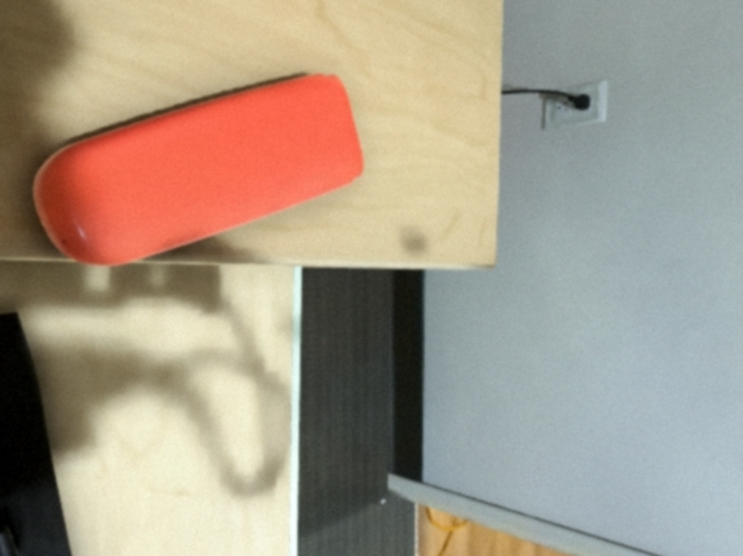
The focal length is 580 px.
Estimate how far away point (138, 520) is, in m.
0.274
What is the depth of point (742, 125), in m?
0.878
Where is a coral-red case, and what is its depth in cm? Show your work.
Position in the image: (246, 175)
Edge pixels: (178, 109), (218, 233)
Apparent size = sqrt((218 - 178)**2 + (233 - 109)**2) = 130 px
Real size ~ 4.0 cm
Depth = focal length * real size / apparent size = 580 * 4.0 / 130 = 17.8 cm
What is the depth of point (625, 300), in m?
1.015
